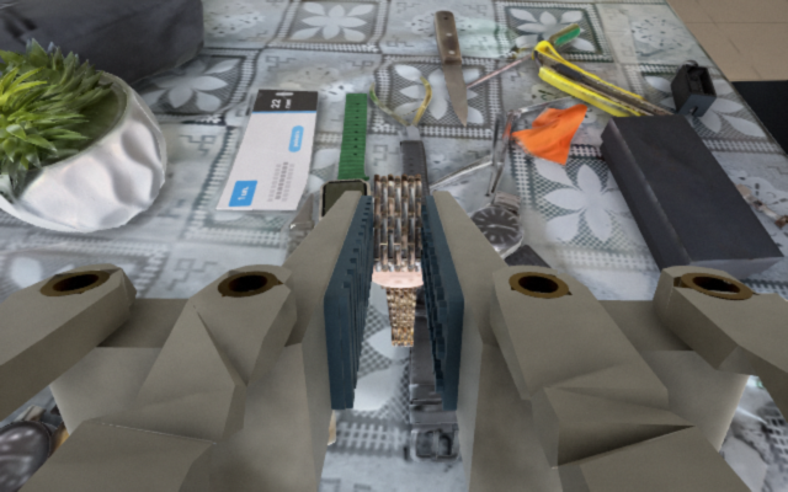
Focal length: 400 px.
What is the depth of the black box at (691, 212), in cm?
32.3
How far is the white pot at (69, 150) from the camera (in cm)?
29.3
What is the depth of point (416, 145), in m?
0.369
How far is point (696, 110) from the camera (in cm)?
39.9
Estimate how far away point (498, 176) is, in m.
0.355
